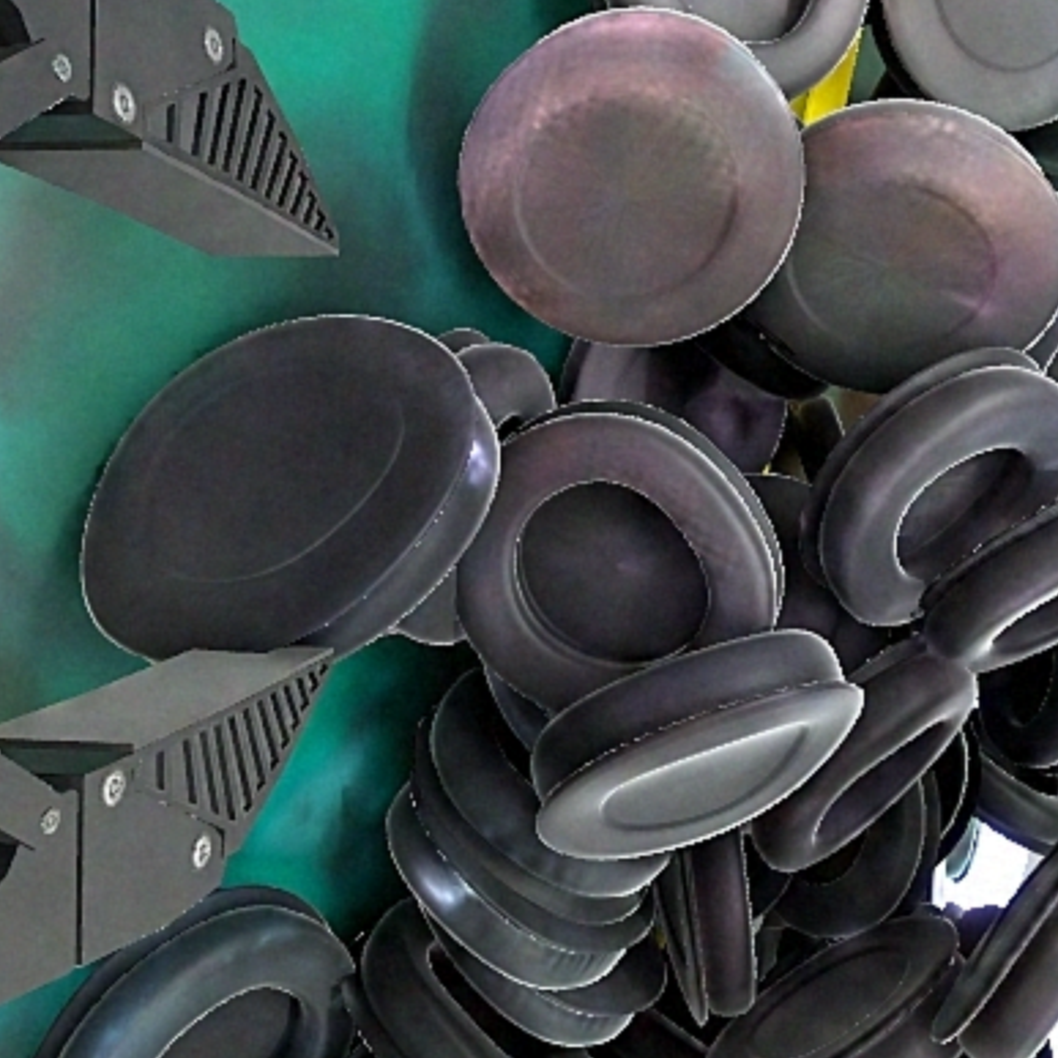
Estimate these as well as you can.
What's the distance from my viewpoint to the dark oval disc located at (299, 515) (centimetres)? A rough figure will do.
20 centimetres

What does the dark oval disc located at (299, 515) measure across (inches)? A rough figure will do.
4 inches

